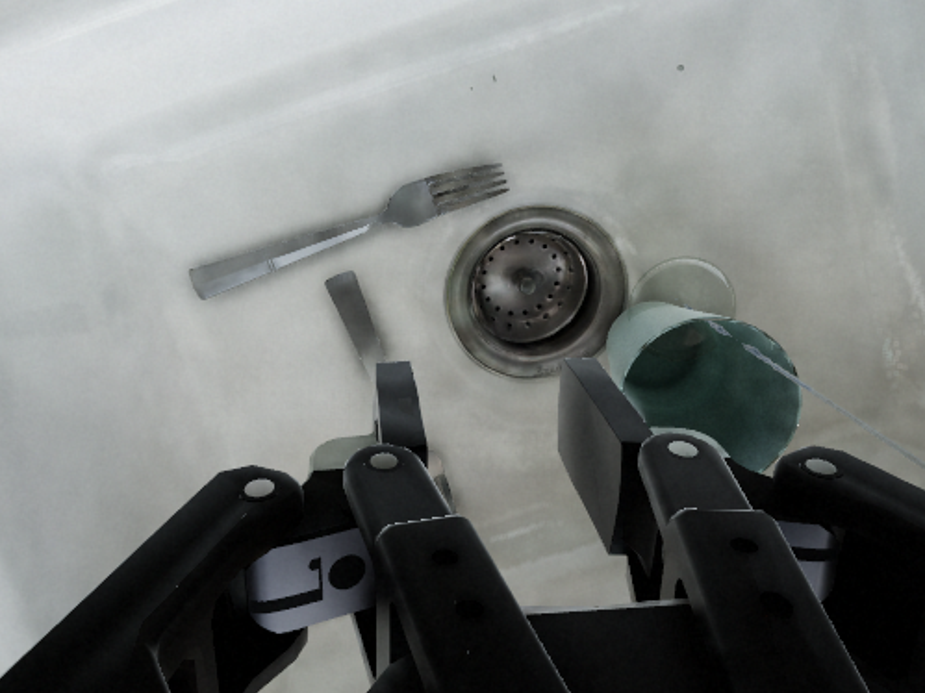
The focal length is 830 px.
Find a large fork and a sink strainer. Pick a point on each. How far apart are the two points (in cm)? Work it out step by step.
Large fork: at (223, 277), depth ≈ 51.6 cm
Sink strainer: at (538, 267), depth ≈ 56.5 cm
Offset across the image ≈ 20.4 cm
Depth offset = 56.5 − 51.6 = 4.9 cm
Total distance = √(offset across the image² + depth offset²) = √(20.4² + 4.9²) = 21.0 cm
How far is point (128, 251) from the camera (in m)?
0.51
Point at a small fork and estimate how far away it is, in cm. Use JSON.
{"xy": [358, 325], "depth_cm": 52.4}
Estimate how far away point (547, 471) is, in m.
0.55
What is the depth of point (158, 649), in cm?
8.9
